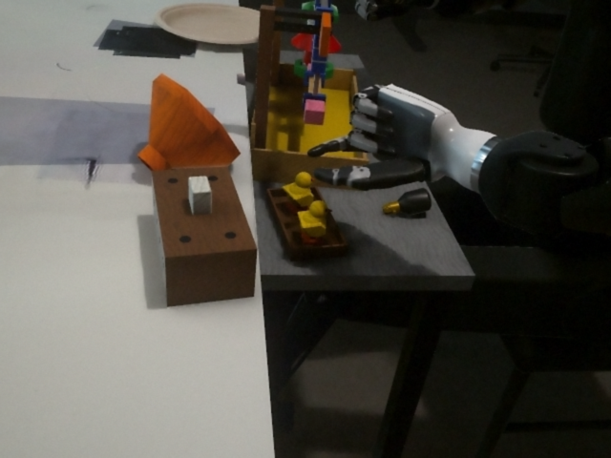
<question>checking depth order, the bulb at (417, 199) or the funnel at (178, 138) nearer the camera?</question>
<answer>funnel</answer>
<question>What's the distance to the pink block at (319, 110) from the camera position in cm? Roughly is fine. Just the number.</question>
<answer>71</answer>
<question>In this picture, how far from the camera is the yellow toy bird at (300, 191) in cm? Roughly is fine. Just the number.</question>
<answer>69</answer>
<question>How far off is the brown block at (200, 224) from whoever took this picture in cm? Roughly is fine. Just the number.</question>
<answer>49</answer>
